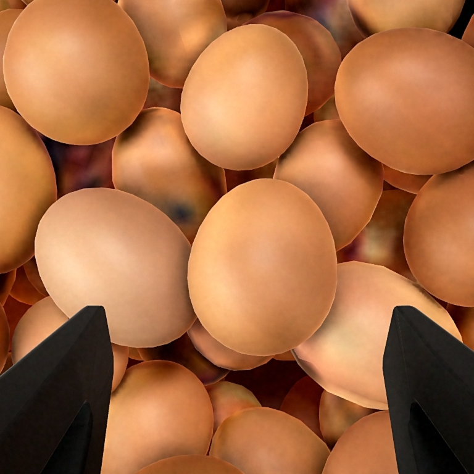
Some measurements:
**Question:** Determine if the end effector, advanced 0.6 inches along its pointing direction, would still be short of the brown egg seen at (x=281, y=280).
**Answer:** Yes.

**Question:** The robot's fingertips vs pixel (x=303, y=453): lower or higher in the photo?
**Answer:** Higher.

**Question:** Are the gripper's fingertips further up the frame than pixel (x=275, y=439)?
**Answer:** Yes.

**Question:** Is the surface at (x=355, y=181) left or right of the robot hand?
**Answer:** Right.

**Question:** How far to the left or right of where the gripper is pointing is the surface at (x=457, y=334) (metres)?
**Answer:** Right 0.063 metres.

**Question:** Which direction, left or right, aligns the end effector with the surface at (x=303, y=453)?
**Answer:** Right.

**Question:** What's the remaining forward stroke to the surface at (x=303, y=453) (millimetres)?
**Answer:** Approximately 38 millimetres.

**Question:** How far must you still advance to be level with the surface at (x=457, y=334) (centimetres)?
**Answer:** Approximately 5.0 centimetres.

